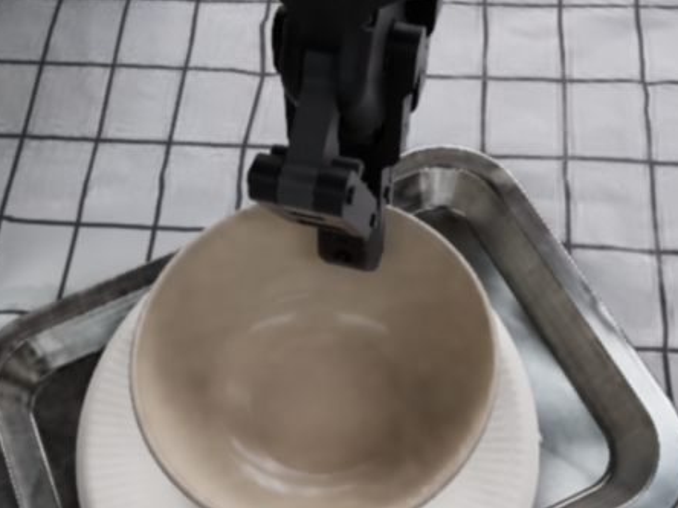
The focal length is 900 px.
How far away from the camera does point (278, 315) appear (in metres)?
0.34

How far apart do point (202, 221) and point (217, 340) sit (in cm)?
10.5

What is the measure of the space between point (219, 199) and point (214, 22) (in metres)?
0.11

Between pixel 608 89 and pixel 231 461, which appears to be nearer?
pixel 231 461

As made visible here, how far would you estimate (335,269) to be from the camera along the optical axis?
33.1cm

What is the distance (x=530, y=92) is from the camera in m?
0.45

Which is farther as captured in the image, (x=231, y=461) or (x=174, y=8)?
(x=174, y=8)

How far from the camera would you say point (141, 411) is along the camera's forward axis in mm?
273

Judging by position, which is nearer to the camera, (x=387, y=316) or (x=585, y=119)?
(x=387, y=316)

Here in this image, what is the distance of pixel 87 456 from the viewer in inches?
13.54

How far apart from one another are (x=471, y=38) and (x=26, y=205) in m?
0.24

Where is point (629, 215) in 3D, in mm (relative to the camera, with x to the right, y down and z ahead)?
(130, -17, 409)

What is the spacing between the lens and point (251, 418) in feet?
1.05

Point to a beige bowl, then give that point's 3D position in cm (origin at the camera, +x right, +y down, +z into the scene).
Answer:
[242, 398], at (-3.5, 5.3, 32.4)

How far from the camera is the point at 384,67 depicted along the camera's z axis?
0.766 ft

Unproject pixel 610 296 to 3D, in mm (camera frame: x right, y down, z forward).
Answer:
(116, 18, 391)

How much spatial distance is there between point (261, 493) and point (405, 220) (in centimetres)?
10.4

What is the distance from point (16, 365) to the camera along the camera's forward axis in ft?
1.22
